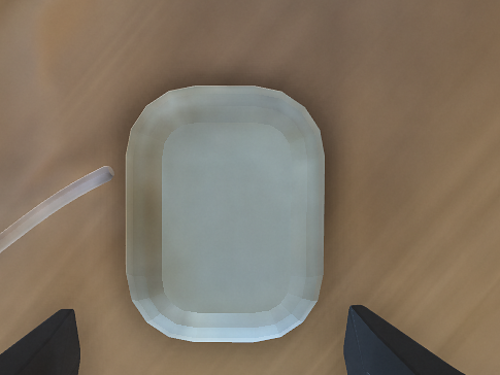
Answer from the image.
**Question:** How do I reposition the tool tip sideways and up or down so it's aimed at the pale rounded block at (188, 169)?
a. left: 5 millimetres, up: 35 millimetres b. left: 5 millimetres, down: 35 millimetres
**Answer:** a.

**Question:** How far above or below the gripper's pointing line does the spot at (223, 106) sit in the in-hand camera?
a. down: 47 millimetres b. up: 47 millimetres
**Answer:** b.

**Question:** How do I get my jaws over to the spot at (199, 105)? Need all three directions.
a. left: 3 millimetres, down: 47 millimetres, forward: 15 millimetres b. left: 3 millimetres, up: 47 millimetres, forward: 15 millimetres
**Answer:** b.

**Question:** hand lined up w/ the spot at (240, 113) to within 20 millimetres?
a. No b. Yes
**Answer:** a.

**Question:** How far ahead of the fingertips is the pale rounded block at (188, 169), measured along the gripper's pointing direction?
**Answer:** 9 millimetres.

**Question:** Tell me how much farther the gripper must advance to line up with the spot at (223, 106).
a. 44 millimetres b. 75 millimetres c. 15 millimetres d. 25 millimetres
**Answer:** c.

